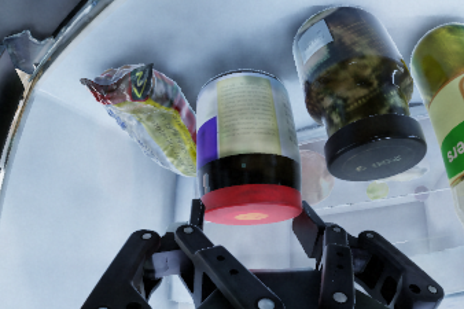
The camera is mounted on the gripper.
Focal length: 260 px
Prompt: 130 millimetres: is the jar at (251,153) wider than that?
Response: No

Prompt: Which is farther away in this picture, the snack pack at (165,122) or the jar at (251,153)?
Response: The snack pack

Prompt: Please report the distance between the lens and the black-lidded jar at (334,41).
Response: 106 millimetres

